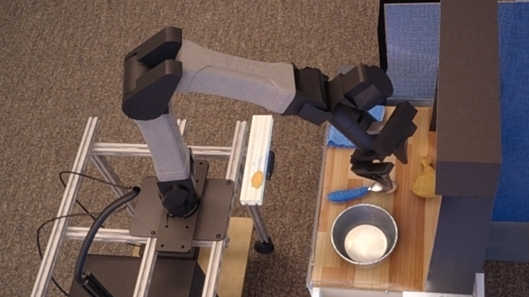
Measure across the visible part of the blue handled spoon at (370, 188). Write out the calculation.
Actual size ~ 13.2 cm
Opposite edges: (326, 197), (396, 184)
Apparent size = sqrt((396 - 326)**2 + (197 - 184)**2) = 71 px
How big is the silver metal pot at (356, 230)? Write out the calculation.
Actual size ~ 11.8 cm
Opposite edges: (342, 257), (387, 212)
Apparent size = sqrt((387 - 342)**2 + (257 - 212)**2) = 64 px
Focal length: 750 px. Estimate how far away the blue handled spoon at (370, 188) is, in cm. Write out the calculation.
Depth = focal length * actual size / apparent size = 750 * 13.2 / 71 = 139.4 cm
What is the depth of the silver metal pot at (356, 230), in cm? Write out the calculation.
Depth = focal length * actual size / apparent size = 750 * 11.8 / 64 = 138.3 cm
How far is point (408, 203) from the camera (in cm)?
137.3
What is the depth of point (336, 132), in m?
1.465
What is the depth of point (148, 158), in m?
2.147
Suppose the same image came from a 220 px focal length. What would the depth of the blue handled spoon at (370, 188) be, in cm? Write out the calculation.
Depth = focal length * actual size / apparent size = 220 * 13.2 / 71 = 40.9 cm
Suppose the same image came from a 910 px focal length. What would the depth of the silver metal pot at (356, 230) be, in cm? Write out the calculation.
Depth = focal length * actual size / apparent size = 910 * 11.8 / 64 = 167.8 cm
